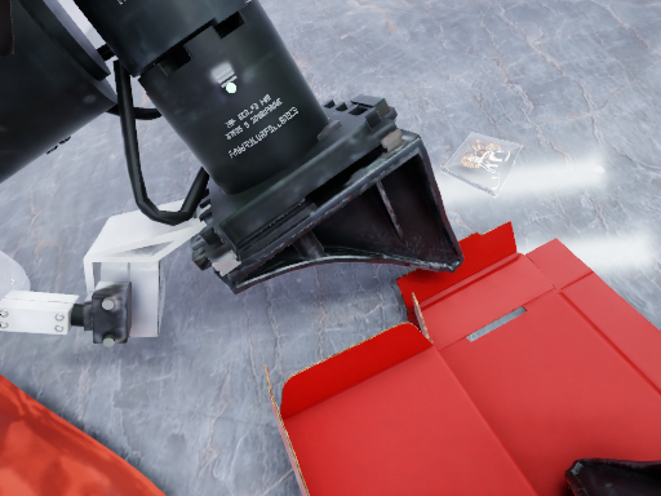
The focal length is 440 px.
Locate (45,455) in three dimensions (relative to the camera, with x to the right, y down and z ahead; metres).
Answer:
(-0.139, 0.101, 0.217)

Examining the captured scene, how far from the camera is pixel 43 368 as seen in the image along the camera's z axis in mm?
284

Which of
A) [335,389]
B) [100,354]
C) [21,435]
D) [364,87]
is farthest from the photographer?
[364,87]

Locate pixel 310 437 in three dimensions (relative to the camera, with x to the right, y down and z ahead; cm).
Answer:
(-0.9, 8.1, 19.0)

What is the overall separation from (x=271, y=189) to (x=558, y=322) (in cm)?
16.2

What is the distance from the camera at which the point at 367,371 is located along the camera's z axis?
7.83 inches

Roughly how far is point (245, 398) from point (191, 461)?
0.130 feet

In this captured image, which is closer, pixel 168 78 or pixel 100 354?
pixel 168 78

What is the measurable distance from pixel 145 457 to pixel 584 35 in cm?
44.2

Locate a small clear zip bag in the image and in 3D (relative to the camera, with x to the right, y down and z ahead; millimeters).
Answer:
(486, 171), at (102, -51, 293)

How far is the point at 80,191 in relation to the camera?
0.393m

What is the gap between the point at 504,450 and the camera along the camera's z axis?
0.176 m

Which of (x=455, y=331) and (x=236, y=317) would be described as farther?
(x=236, y=317)

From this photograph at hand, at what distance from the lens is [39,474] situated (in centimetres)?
20.6

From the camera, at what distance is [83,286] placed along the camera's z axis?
12.63 inches

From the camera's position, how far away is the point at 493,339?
228 mm

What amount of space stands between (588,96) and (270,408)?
1.009ft

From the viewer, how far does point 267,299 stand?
0.278 m
